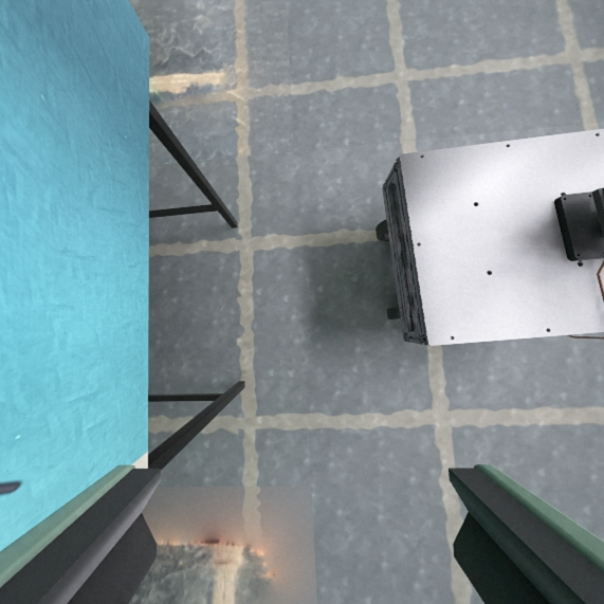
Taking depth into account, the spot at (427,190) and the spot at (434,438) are 36.2 in apart.
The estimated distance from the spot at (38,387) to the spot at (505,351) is 50.5 in.
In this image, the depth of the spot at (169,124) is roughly 40.5 in.
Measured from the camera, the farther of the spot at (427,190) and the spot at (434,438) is the spot at (434,438).
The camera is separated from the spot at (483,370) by 33.4 in.
